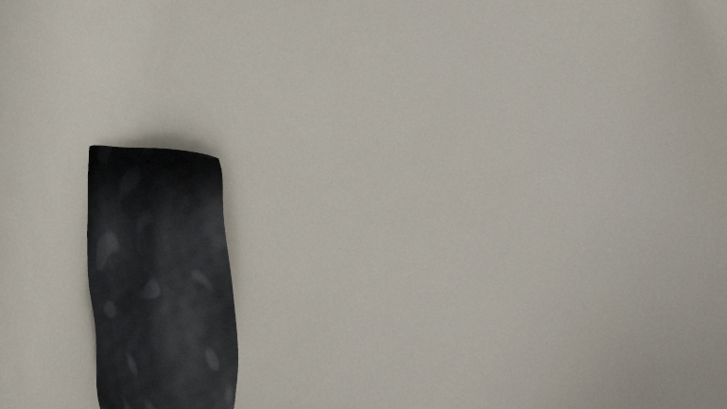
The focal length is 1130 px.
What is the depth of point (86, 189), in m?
0.267
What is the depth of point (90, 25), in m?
0.272
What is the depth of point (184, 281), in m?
0.263
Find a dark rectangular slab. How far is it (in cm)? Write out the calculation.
Pixel: (149, 284)
Edges: (88, 289), (231, 278)
Size in pixels = √((231 - 88)² + (289 - 278)²) = 143 px
Actual size ≈ 3.3 cm
Depth = focal length · actual size / size in pixels = 1130 · 3.3 / 143 = 26.1 cm
